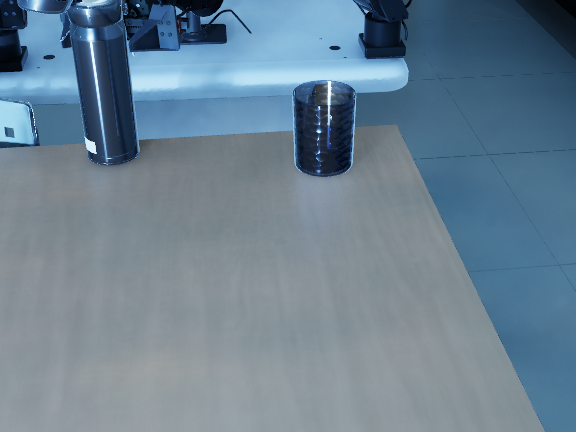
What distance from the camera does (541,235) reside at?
2329mm

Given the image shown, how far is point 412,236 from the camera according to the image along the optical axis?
97.3cm

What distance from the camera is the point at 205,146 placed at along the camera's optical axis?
3.813 ft

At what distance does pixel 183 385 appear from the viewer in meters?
0.776

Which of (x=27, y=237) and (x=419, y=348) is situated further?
(x=27, y=237)

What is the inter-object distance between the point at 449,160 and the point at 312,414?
2034 mm

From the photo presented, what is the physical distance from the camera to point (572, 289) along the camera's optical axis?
212.4cm

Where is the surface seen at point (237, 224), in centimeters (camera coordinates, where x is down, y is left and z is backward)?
(1.0, 5.7, -99.9)

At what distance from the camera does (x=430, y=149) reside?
275.4 cm

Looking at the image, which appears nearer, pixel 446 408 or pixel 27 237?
pixel 446 408

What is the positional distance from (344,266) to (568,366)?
114.2 centimetres

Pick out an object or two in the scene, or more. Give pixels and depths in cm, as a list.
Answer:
- dark insulated bottle (98, 109): 107.8 cm
- dark cup (315, 99): 110.9 cm

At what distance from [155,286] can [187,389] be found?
0.521ft

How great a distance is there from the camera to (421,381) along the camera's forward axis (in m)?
0.775

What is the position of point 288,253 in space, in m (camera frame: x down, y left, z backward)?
(0.040, -0.001, -0.948)

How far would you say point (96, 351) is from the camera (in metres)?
0.817

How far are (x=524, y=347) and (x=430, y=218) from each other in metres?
1.050

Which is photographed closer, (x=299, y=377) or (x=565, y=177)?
(x=299, y=377)
